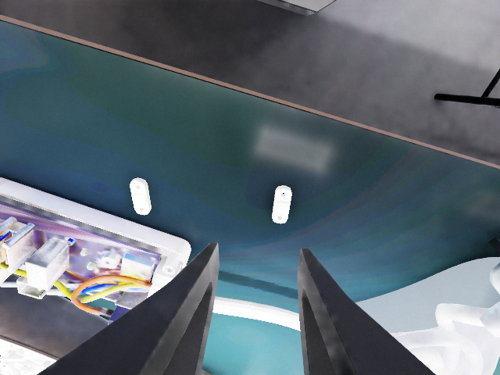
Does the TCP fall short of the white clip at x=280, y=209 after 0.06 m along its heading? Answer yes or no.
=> no
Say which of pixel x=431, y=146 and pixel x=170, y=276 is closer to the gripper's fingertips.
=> pixel x=170, y=276
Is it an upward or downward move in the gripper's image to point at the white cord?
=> down
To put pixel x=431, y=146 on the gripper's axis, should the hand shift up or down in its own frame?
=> up
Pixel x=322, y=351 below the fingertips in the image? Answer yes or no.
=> yes
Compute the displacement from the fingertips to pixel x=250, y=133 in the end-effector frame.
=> left 0.006 m; up 0.040 m; forward 0.034 m
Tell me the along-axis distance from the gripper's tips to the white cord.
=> around 0.014 m
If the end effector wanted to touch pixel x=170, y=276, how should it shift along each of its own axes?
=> left 0.046 m; down 0.032 m; forward 0.015 m
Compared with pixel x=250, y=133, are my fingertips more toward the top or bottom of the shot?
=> bottom
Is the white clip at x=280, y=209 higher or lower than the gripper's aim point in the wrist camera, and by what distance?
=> up 0.003 m
